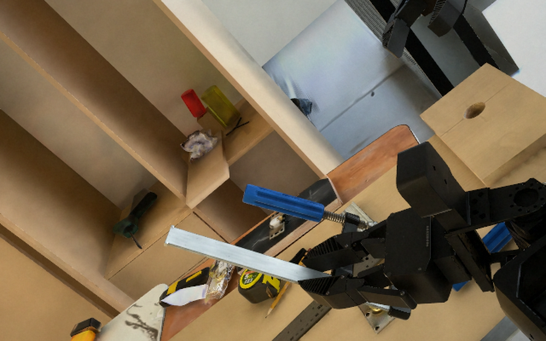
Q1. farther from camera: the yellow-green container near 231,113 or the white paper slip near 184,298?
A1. The yellow-green container.

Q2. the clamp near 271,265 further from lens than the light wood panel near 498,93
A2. No.

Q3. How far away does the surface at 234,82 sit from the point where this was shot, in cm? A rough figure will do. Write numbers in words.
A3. One hundred sixty-four centimetres.

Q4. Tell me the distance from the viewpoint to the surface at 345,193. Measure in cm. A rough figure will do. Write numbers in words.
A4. One hundred seven centimetres.

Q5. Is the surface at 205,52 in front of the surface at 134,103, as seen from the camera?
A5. Yes.

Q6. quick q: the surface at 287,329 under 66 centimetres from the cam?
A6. No.

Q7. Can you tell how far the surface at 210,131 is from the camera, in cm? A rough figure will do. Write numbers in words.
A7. Two hundred one centimetres.

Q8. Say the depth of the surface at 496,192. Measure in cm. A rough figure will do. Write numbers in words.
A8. Fifty centimetres.

